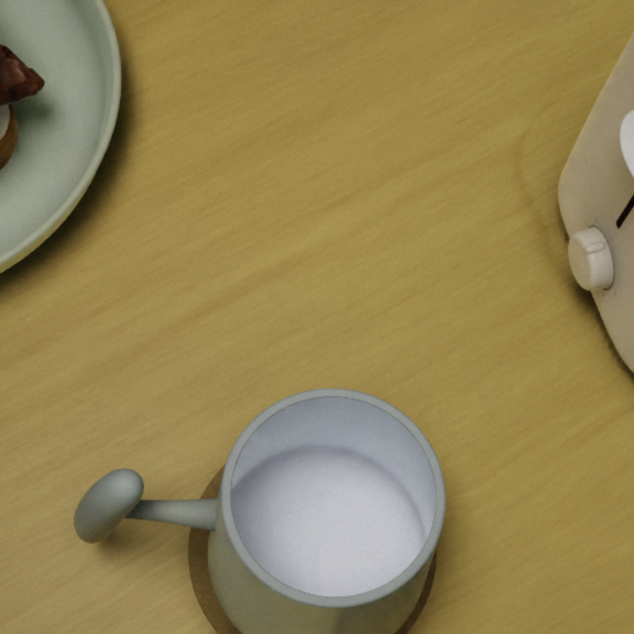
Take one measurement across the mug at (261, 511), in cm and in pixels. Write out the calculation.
True span: about 13.4 cm
Edge pixels: (75, 511), (445, 511)
Span in the image = 445 - 75 = 370 px
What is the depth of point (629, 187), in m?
0.52
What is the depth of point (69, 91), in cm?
61.0
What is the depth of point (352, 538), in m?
0.54
